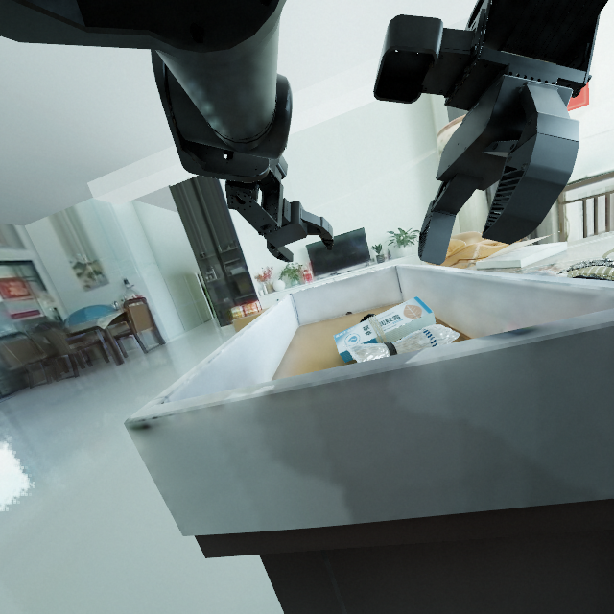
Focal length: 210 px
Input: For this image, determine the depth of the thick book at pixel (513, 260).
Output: The thick book at pixel (513, 260) sits about 609 millimeters away.
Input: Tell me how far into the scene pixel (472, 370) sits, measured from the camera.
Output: 108 millimeters.
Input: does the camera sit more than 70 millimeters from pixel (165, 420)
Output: yes
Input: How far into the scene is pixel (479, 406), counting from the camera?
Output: Roughly 112 millimeters from the viewpoint.
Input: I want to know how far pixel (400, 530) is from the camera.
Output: I'd estimate 151 millimeters.
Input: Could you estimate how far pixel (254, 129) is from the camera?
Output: 191 millimeters from the camera.
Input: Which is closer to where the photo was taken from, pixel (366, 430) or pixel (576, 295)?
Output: Closer: pixel (366, 430)
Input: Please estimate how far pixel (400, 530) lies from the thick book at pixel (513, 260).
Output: 761 millimeters
